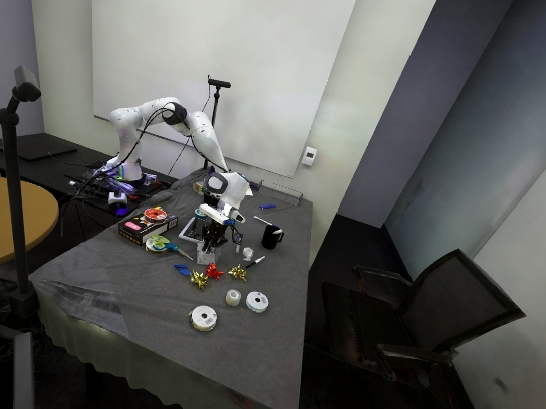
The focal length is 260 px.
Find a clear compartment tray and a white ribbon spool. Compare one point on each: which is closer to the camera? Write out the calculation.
Clear compartment tray: at (296, 195), depth ≈ 195.8 cm
White ribbon spool: at (200, 316), depth ≈ 83.9 cm
Comparison: 83.9 < 195.8
Closer: white ribbon spool
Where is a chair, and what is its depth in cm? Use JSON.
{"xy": [457, 314], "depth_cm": 116.7}
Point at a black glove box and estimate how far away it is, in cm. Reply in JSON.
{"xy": [130, 227], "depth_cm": 111.2}
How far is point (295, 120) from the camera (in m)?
1.813
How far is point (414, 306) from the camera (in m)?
1.429
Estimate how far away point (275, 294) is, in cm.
103.6
